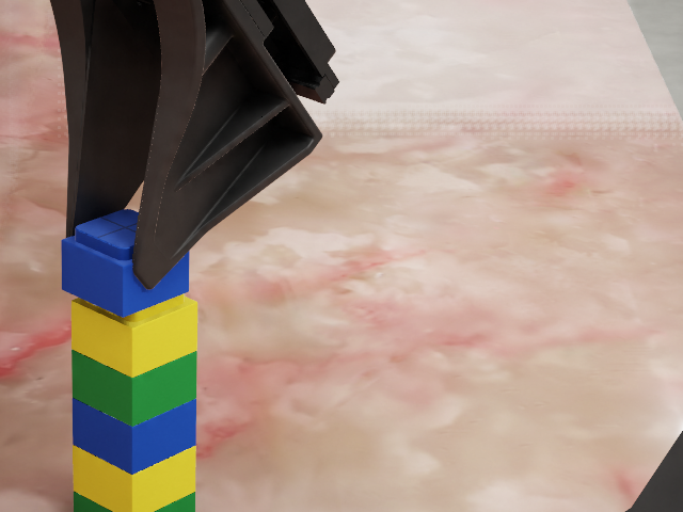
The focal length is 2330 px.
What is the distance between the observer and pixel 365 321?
1.038 m

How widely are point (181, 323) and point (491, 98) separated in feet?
1.713

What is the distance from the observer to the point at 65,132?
124.3cm

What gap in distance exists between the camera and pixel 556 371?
998 mm

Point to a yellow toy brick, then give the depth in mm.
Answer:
[120, 347], 811 mm

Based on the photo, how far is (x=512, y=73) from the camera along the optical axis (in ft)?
4.440

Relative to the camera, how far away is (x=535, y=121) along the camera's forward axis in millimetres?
1281

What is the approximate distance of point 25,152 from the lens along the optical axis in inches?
47.86

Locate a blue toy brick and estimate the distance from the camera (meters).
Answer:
(101, 261), 0.799 meters

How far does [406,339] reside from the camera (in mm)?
1023

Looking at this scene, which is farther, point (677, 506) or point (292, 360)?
point (292, 360)

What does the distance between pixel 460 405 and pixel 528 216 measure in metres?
0.211

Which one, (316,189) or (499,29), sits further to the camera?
(499,29)

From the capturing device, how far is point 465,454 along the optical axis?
92.8 centimetres

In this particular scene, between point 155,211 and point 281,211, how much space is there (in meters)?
0.366

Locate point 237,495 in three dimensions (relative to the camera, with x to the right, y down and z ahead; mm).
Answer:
(-40, 92, 892)

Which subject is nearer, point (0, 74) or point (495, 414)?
point (495, 414)

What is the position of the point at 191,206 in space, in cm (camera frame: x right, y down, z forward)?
(-5.1, -1.7, 80.1)

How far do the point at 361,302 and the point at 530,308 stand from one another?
0.077 metres
